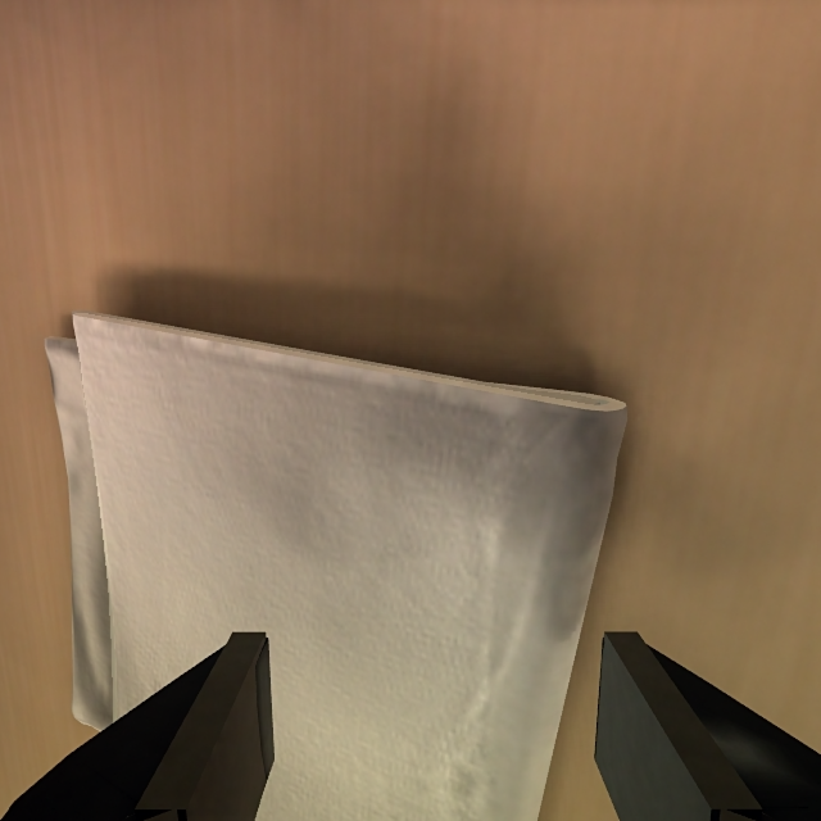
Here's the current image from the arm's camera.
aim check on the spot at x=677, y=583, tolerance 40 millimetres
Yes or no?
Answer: No
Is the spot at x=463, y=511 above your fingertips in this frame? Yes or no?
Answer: Yes
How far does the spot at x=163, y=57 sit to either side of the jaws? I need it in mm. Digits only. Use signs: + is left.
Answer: 69
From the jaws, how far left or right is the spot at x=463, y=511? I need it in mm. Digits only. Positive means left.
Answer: -7
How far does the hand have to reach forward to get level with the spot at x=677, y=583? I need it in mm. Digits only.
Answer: 25
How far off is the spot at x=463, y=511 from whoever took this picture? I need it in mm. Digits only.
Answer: 119
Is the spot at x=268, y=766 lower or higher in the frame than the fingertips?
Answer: Lower
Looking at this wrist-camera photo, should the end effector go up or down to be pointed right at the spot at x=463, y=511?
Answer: up
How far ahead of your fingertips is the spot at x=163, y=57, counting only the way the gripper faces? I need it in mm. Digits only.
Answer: 62
